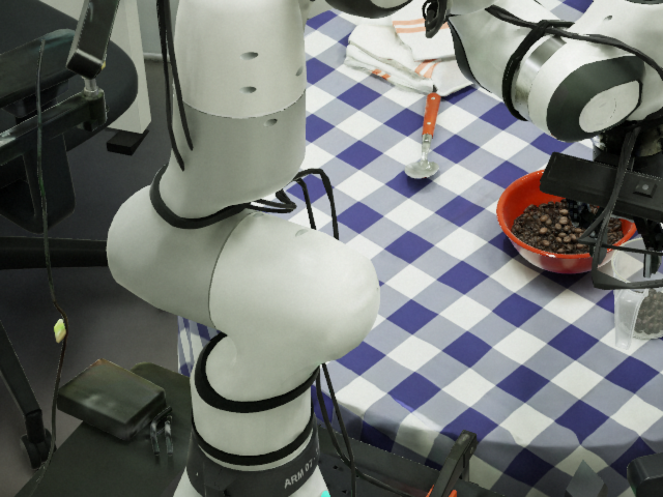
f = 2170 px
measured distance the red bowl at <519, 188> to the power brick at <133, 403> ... 0.54 meters
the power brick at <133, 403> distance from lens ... 2.28 meters
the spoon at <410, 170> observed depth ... 2.61 meters
